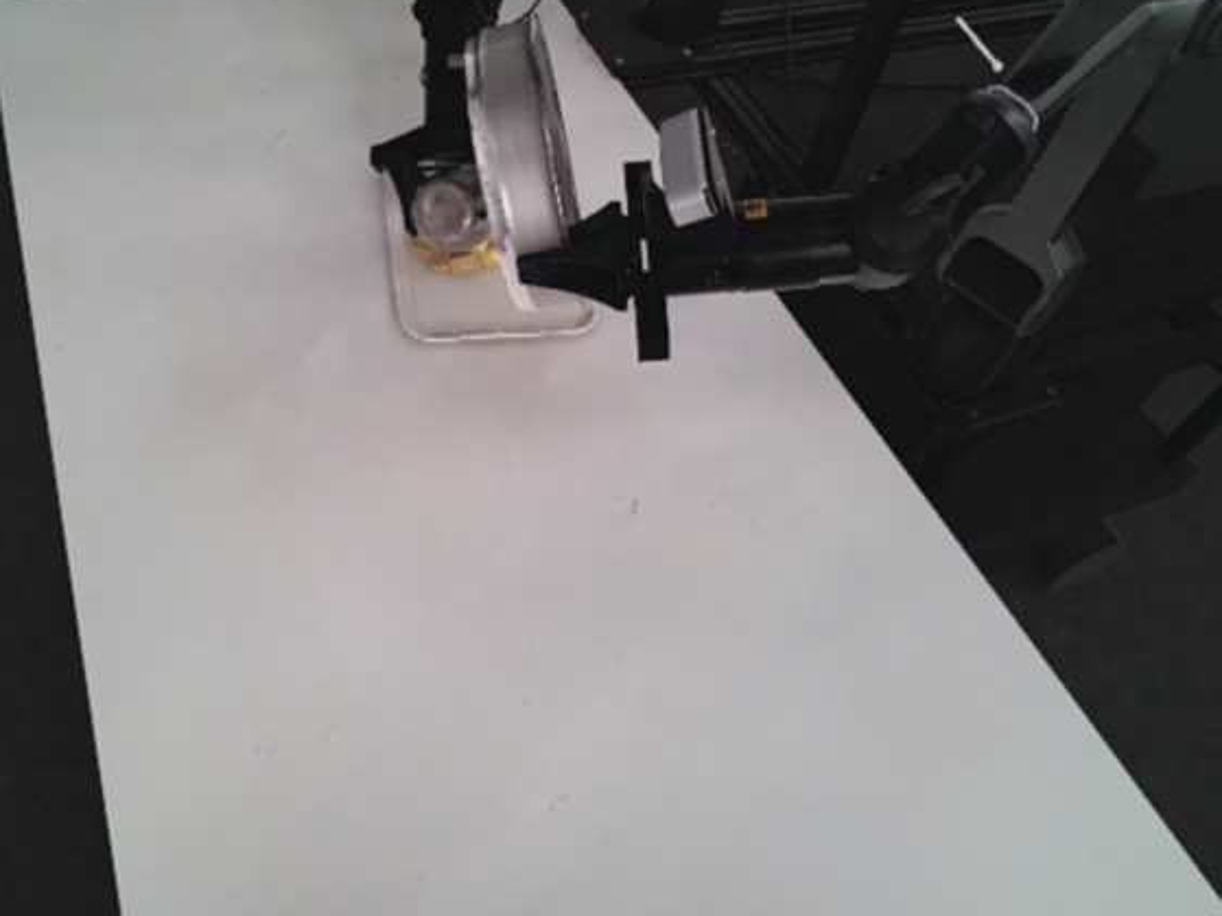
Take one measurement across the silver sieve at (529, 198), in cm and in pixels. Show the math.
Real size: about 19.0 cm
Edge pixels: (498, 24), (550, 309)
Size in pixels = sqrt((550 - 498)^2 + (309 - 24)^2) = 290 px
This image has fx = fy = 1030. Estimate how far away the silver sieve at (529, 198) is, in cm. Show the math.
Distance from the camera = focal length * real size / size in pixels = 1030 * 19.0 / 290 = 67.5 cm
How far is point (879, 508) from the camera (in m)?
0.898
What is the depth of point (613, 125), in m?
1.208
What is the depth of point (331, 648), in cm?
76.0
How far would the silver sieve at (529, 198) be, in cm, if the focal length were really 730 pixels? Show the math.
Distance from the camera = focal length * real size / size in pixels = 730 * 19.0 / 290 = 47.8 cm
